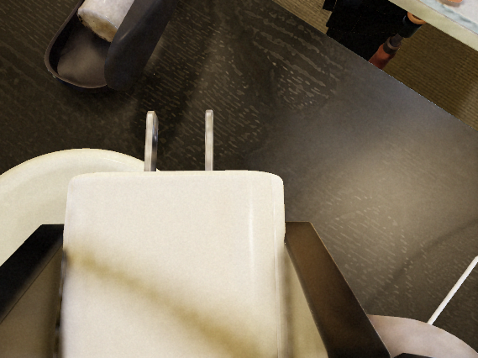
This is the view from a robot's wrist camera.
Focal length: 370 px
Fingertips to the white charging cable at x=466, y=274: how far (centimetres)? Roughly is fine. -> Something like 28 cm.
